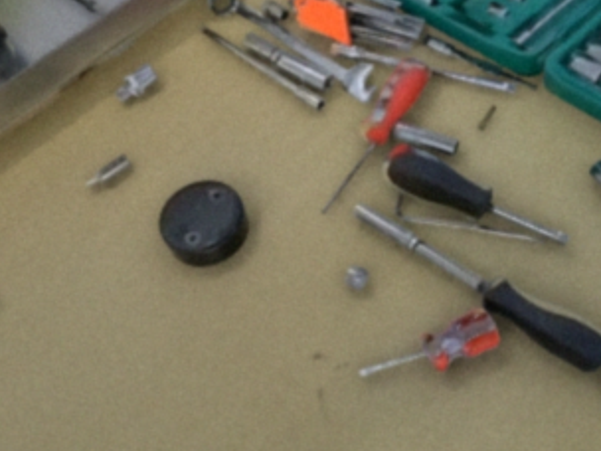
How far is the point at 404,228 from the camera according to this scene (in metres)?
0.511

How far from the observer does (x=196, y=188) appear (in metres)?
0.552

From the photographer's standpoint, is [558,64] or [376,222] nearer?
[376,222]

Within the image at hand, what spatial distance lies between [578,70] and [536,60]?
0.104 ft

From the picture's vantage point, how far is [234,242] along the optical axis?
20.98 inches

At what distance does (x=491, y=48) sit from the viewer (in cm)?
58.8

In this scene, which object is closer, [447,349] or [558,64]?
[447,349]

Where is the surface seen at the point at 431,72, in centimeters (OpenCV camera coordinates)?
(10.2, -11.9, 59.3)

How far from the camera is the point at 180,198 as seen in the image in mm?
550

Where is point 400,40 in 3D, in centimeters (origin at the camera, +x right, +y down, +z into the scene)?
(8.2, -15.1, 62.3)

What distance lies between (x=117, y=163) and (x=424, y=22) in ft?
0.884

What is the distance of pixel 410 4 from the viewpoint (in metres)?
0.631

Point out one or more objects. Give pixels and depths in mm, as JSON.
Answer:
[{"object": "black handled screwdriver", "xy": [560, 331], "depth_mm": 441}, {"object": "black handled driver", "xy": [422, 169], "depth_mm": 516}]

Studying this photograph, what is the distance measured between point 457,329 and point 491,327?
0.064 feet

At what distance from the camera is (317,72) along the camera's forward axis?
599 millimetres

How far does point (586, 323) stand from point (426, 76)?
0.227 m

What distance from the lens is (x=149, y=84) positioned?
2.093 ft
